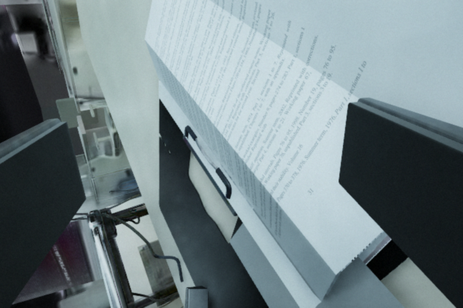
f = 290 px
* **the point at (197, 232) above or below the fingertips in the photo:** below
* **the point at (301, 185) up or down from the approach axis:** down
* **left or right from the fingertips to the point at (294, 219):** right
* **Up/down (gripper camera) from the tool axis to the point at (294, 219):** down
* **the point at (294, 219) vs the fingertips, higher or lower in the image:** lower
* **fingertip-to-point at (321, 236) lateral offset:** right: 5.8 centimeters
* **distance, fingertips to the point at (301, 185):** 8.0 centimeters
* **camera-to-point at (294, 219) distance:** 16.1 centimeters
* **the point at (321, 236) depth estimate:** 14.6 centimeters
